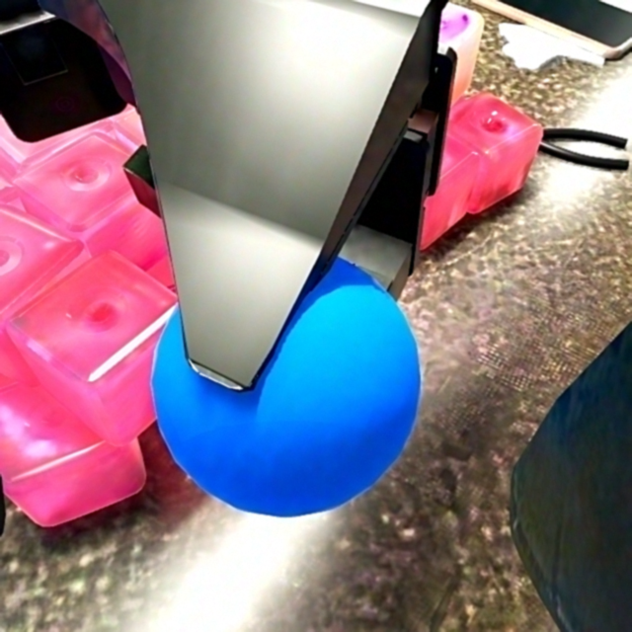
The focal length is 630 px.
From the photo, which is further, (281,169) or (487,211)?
(487,211)

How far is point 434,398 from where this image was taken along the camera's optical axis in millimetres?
350

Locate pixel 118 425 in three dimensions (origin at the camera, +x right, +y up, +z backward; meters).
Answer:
(-0.080, -0.044, -0.254)

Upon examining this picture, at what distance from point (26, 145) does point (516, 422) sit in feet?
0.961

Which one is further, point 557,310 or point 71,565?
point 557,310

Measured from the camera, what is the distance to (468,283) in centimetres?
40.1

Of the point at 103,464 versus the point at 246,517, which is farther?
the point at 246,517

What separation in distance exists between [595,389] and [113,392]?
0.205m

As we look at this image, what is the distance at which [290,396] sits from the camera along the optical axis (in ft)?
0.346

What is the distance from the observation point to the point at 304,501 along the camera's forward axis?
0.377 feet

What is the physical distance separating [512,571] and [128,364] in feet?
0.656

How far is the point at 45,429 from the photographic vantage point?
10.92 inches

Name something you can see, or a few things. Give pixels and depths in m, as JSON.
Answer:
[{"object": "white scrap", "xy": [541, 44], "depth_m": 0.562}, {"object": "black snips", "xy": [618, 165], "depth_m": 0.466}, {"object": "blue ball", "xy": [253, 456], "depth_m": 0.108}, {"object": "pink cube", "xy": [77, 320], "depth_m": 0.248}]

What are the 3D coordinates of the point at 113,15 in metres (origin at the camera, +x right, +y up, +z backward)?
(-0.042, 0.062, -0.128)

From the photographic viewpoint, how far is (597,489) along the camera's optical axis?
0.211ft

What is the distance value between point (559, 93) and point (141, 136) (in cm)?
38.0

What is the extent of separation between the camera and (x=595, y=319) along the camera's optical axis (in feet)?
1.263

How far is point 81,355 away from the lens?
23.6 centimetres
